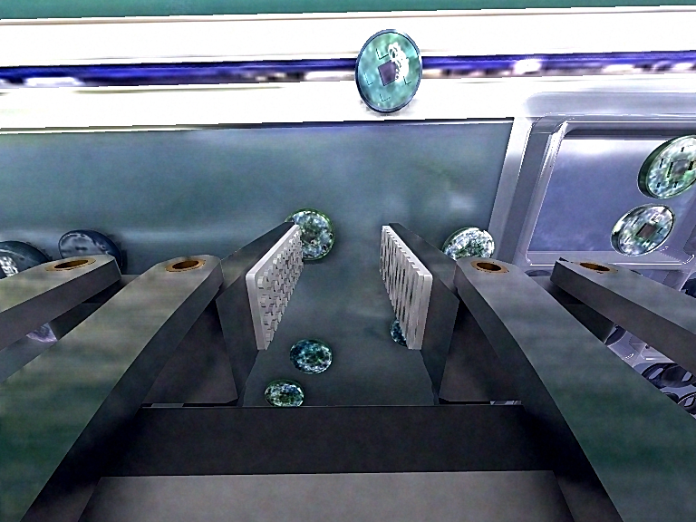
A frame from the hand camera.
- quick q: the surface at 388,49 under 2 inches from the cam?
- No.
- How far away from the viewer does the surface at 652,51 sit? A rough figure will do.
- Approximately 10 centimetres.
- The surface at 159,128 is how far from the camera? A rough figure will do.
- Estimated at 11 centimetres.
